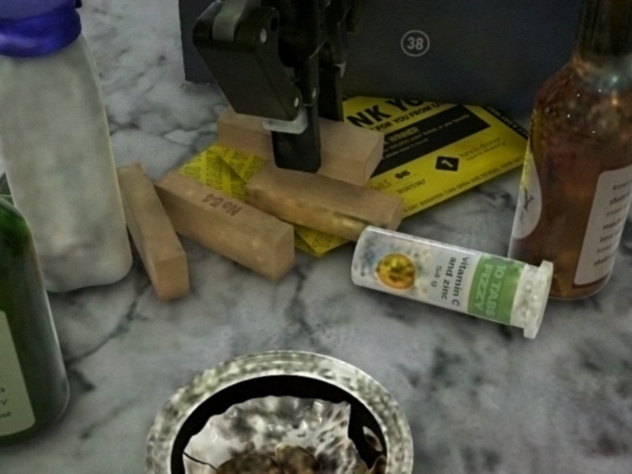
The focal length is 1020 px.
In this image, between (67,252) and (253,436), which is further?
(67,252)

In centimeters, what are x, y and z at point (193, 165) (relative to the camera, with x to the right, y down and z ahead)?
(-6.6, -3.8, 54.6)

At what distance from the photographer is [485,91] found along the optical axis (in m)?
0.58

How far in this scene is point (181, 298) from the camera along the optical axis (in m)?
0.47

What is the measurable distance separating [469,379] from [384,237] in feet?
0.25

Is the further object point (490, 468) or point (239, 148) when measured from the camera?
point (239, 148)

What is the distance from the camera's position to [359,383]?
35.6 centimetres

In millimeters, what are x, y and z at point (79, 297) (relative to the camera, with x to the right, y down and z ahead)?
(-110, 28, 475)

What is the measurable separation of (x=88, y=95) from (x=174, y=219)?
101mm

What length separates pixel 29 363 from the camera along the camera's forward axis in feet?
1.26

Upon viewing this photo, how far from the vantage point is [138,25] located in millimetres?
664

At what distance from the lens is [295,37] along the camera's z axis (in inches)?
16.59

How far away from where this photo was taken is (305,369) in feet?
1.19

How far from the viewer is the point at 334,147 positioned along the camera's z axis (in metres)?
0.47

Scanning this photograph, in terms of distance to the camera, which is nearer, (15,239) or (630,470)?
(15,239)

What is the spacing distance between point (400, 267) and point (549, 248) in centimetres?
6.7

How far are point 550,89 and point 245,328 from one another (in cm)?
17.0
